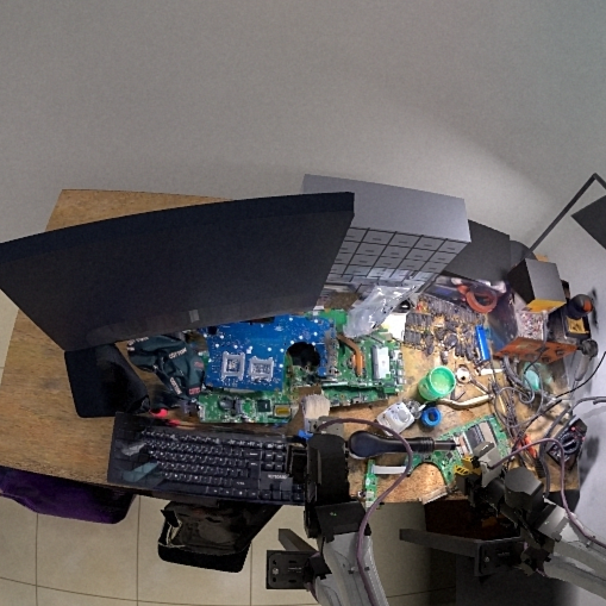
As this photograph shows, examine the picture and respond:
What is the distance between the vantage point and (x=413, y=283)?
932 millimetres

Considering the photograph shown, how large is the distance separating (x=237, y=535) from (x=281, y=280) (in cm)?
94.6

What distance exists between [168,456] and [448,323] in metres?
0.693

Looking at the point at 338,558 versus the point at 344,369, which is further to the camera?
the point at 344,369

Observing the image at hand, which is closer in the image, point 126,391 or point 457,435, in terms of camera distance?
point 126,391

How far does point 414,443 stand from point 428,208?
472 mm

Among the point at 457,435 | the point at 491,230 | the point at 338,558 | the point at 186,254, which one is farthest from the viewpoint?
the point at 491,230

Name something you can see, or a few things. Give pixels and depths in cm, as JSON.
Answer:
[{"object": "computer screen", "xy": [195, 282], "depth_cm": 63.4}, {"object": "lamp", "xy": [594, 217], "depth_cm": 60.9}, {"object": "black keyboard", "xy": [205, 467], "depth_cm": 73.5}, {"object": "blue circuit board", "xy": [247, 350], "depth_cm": 84.0}]

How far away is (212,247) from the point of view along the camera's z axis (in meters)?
0.558

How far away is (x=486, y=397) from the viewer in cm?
90.6

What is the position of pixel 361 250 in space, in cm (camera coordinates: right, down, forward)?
(11.0, -10.1, 80.1)

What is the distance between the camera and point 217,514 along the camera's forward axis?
113.4 centimetres

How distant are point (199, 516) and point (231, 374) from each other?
23.92 inches

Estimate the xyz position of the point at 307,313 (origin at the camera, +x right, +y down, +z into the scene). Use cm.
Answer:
(1.0, 2.3, 89.9)

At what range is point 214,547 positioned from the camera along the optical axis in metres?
1.215

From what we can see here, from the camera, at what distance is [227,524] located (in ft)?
3.828

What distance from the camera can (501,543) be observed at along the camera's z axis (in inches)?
29.71

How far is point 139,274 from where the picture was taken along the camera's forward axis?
22.48 inches
